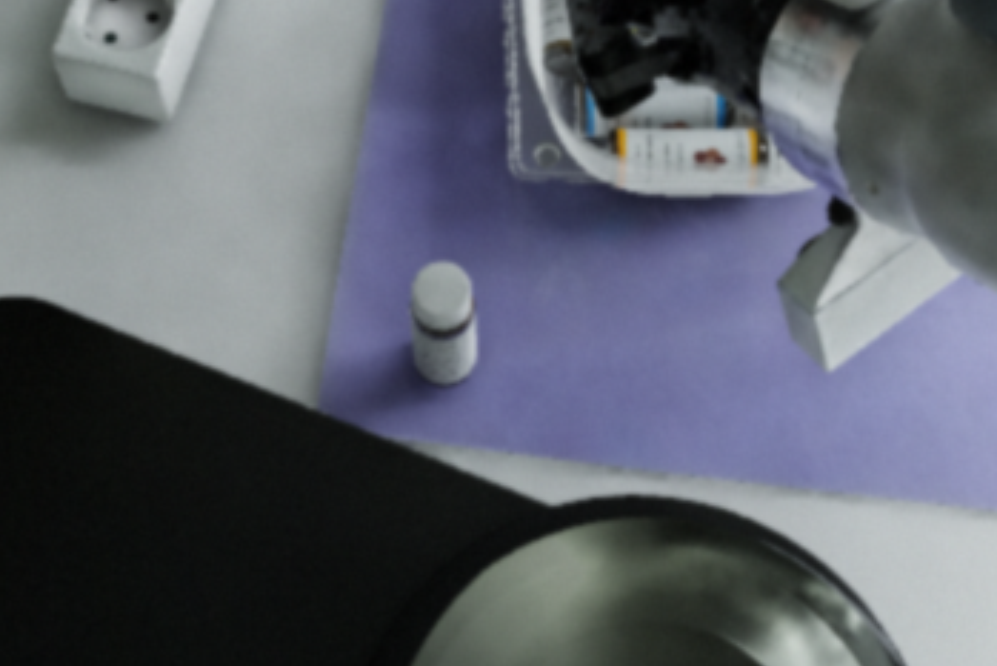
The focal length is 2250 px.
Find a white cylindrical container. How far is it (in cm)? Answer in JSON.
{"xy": [447, 358], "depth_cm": 84.1}
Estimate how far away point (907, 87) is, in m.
0.678
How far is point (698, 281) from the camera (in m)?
0.897
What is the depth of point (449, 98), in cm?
92.9
